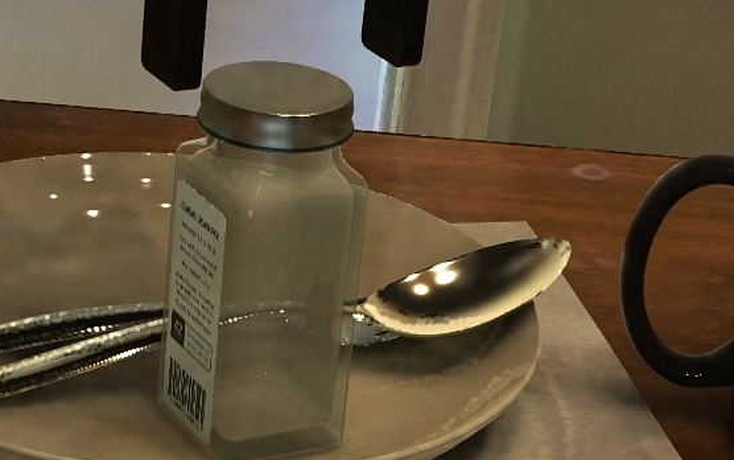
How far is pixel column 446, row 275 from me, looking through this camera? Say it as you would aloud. Eighty-one centimetres.
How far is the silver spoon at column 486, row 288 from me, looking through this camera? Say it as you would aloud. Eighty centimetres.
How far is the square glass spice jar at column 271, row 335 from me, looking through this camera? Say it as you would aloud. Seventy-one centimetres.
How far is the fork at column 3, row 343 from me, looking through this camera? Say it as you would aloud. Seventy-seven centimetres.
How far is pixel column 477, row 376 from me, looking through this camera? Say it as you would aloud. Seventy-eight centimetres.
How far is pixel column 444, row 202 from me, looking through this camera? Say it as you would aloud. Ninety-three centimetres.
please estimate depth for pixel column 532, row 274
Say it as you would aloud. Eighty centimetres.
